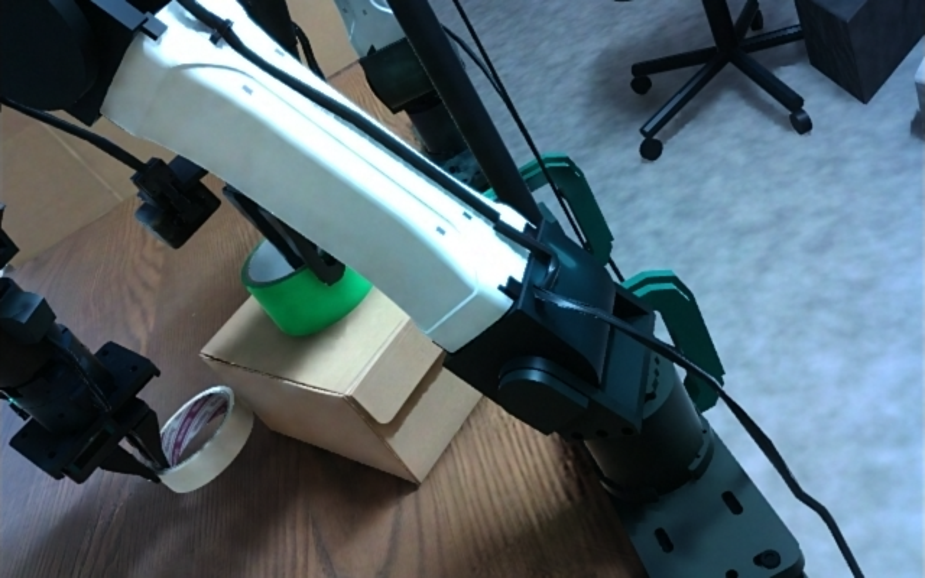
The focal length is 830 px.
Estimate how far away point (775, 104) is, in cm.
206.3
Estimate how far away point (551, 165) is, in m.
0.769
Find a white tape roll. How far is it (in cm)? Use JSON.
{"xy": [178, 426], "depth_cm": 72.0}
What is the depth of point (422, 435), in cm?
58.2
